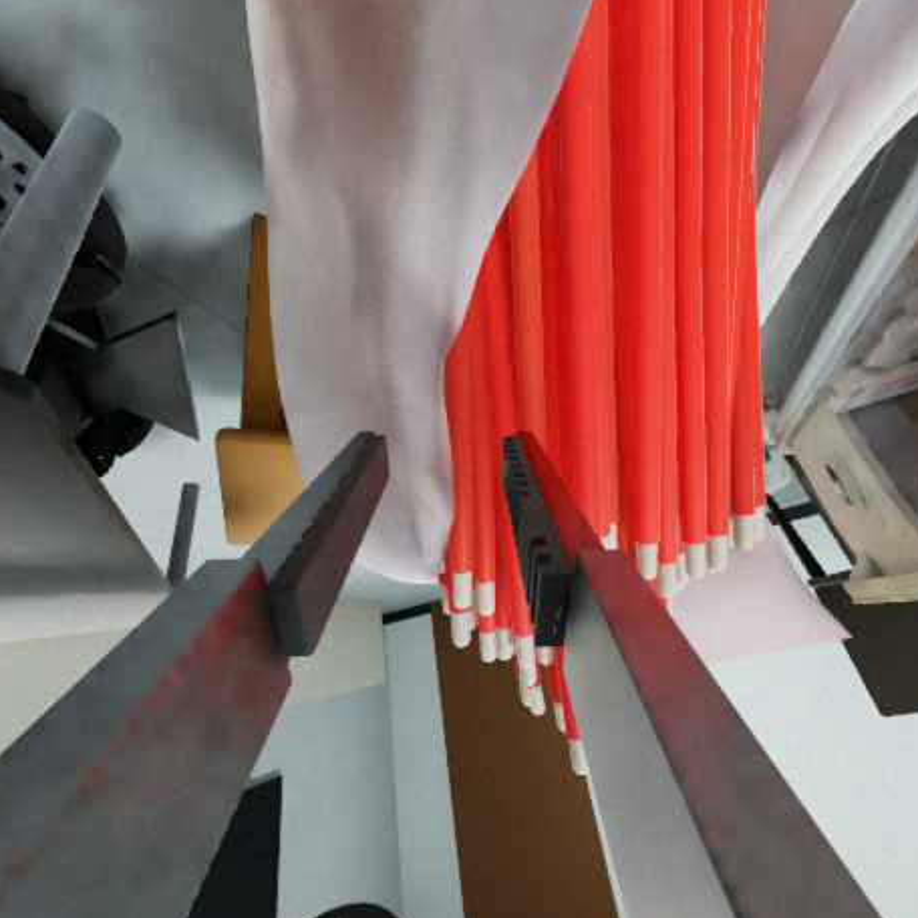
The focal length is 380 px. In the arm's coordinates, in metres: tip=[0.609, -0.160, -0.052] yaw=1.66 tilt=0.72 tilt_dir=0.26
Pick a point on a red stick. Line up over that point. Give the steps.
Red stick: at (536, 403)
Spot straight below the gripper: (440, 408)
Gap right in the picture ≈ 0.032 m
Gap up in the picture ≈ -0.020 m
Picture right, in the arm's axes = (cos(yaw), sin(yaw)) = (cos(1.66), sin(1.66)) = (-0.089, 0.996)
Picture up, in the arm's axes = (-sin(yaw), cos(yaw)) = (-0.996, -0.089)
Move = gap right × picture right + gap up × picture up = 0.032 × (-0.089, 0.996) + (-0.020) × (-0.996, -0.089) = (0.017, 0.034) m
New position = tip + move = (0.609, -0.160) + (0.017, 0.034) = (0.626, -0.126) m
Length of the move = √(0.017² + 0.034²) = 0.038 m
Lined up before the move (within 0.02 m)? 0.038 ≥ 0.02, so no
